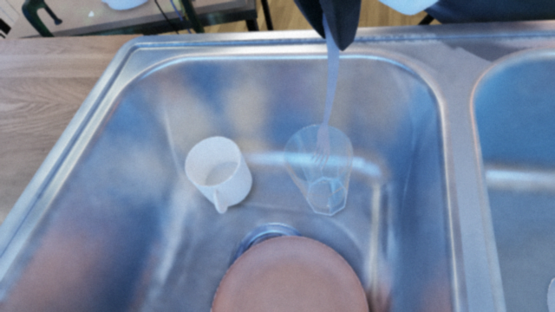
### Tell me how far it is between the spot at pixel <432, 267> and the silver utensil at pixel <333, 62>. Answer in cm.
18.6 cm

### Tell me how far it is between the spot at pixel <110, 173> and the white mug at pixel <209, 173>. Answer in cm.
16.4 cm

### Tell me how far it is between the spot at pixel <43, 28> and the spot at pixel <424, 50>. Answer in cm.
85.5 cm

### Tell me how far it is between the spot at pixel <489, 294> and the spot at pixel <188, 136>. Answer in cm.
42.0 cm

